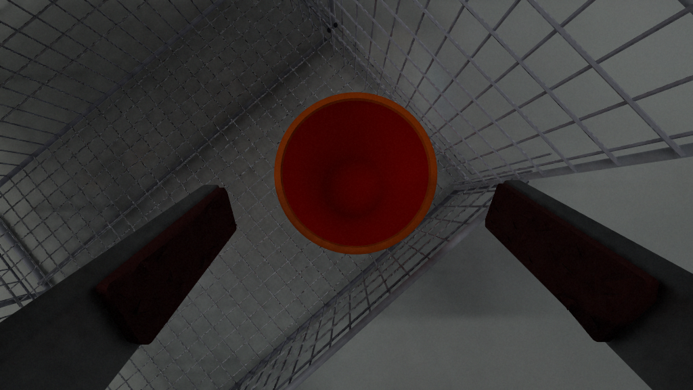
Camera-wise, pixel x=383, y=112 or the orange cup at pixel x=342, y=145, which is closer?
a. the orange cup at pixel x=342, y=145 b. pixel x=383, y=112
b

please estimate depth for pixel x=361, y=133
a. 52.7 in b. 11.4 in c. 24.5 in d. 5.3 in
d

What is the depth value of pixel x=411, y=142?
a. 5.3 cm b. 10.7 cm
b

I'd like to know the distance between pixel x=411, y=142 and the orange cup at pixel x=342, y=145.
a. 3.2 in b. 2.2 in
b

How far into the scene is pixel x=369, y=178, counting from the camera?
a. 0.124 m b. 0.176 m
b

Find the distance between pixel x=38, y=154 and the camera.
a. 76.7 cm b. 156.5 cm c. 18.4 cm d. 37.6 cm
c

